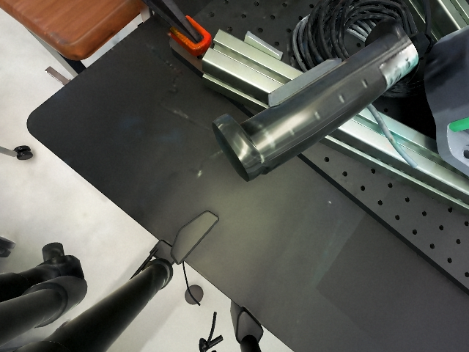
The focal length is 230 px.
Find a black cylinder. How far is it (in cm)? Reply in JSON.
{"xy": [249, 154], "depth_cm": 15.7}
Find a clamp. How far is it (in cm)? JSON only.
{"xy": [178, 20], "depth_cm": 22.6}
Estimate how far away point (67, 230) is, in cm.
90.4
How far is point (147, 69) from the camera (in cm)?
24.6
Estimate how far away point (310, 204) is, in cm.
25.2
